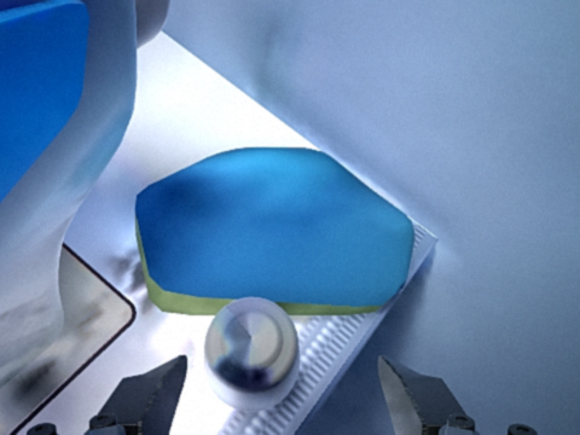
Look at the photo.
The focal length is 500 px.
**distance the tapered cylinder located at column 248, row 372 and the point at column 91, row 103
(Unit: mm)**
Just about 137 mm.

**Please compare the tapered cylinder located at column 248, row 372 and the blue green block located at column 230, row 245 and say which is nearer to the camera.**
Should be the tapered cylinder.

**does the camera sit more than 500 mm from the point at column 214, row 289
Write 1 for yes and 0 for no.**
0

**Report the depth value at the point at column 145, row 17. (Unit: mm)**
Somewhere near 211 mm.

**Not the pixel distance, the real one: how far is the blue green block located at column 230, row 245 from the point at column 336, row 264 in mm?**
Straight line: 73 mm.

